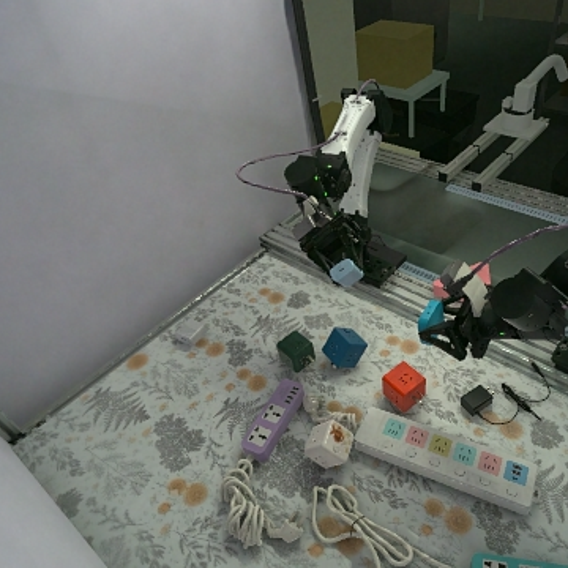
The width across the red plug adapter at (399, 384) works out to 76 millimetres.
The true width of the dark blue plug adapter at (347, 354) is 77 millimetres.
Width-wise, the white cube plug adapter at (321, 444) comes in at 80 millimetres.
